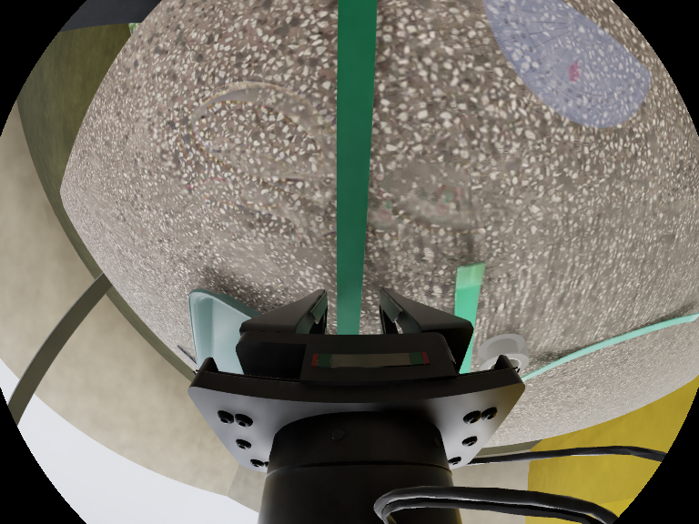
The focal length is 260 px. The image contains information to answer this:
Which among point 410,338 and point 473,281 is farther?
point 473,281

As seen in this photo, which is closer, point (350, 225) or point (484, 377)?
point (484, 377)

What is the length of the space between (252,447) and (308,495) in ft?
0.148

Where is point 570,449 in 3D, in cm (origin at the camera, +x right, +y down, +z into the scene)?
(13.7, 11.6, 8.4)

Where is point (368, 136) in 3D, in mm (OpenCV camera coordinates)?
(8, -55, 103)

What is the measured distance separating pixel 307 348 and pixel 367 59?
0.110 meters

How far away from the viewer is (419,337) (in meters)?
0.077

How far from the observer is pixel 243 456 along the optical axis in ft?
0.248

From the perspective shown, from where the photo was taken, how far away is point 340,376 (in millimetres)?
63

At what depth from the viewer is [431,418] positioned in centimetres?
6.1

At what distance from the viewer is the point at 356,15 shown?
68mm

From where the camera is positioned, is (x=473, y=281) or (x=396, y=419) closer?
(x=396, y=419)

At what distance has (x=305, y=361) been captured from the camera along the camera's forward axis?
68 mm

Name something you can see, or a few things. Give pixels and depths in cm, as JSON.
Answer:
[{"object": "light green strip", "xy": [471, 286], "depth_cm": 12.7}, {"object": "translucent protractor", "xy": [527, 42], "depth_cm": 5.7}]

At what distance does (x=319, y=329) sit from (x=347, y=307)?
0.028 meters

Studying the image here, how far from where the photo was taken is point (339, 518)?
3.2 cm

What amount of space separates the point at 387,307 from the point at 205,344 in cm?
25.7

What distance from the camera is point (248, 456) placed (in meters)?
0.075
